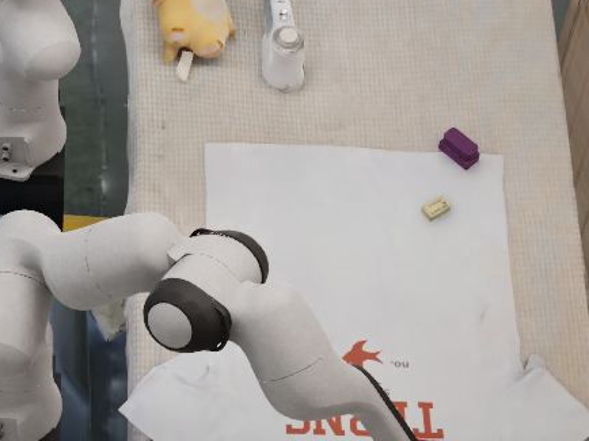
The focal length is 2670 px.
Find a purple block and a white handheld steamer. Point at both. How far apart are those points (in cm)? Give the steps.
Purple block: at (470, 155), depth ≈ 433.2 cm
White handheld steamer: at (282, 64), depth ≈ 439.8 cm
Offset across the image ≈ 33.5 cm
Depth offset = 439.8 − 433.2 = 6.6 cm
Distance = √(offset across the image² + depth offset²) = √(33.5² + 6.6²) = 34.1 cm
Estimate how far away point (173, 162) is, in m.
4.347
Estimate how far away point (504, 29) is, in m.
4.539
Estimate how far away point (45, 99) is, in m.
4.199
